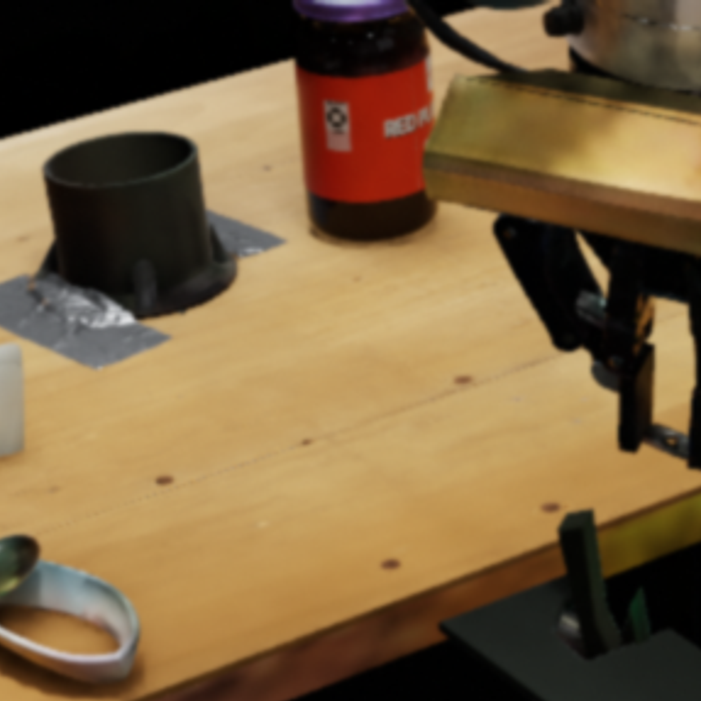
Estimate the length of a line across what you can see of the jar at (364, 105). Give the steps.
Actual size ≈ 11.7 cm
Opposite edges: (361, 22), (371, 241)
Apparent size = √((371 − 361)² + (241 − 22)²) = 219 px
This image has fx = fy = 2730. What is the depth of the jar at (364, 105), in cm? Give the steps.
Distance from the camera = focal length × actual size / apparent size = 2730 × 11.7 / 219 = 145.8 cm
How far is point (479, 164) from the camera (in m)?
0.85
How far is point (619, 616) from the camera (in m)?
2.16
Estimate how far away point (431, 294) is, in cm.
136.8
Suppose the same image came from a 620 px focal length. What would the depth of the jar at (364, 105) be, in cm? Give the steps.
Distance from the camera = focal length × actual size / apparent size = 620 × 11.7 / 219 = 33.1 cm
